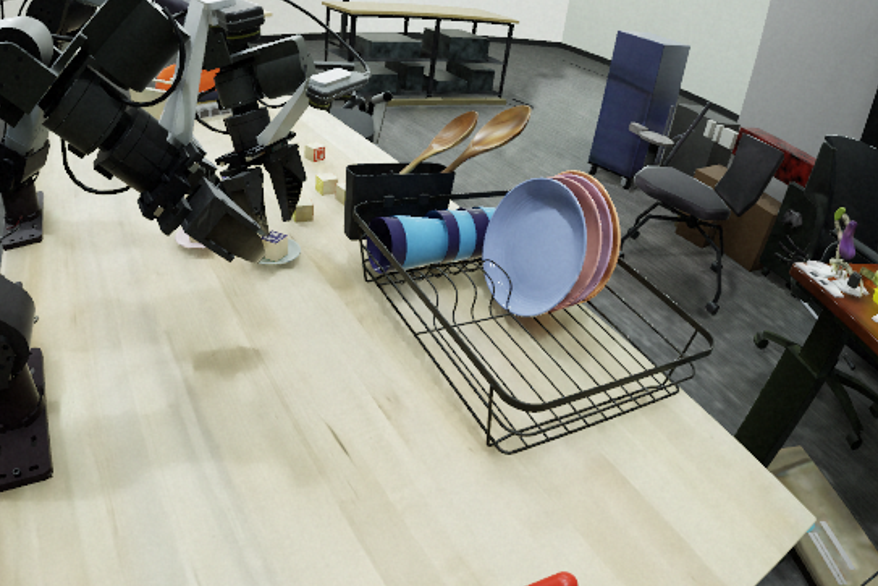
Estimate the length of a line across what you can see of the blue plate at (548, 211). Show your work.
True span ≈ 17.2 cm
Edge pixels: (535, 178), (535, 315)
Span in pixels = 315 − 178 = 137 px
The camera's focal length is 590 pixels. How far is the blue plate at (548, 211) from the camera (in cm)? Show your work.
Depth = focal length × true span ÷ span in pixels = 590 × 17.2 ÷ 137 = 74.1 cm
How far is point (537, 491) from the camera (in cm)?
53.3
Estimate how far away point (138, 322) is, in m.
0.679
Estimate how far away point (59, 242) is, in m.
0.820
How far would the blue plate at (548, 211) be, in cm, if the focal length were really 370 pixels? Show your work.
Depth = focal length × true span ÷ span in pixels = 370 × 17.2 ÷ 137 = 46.5 cm
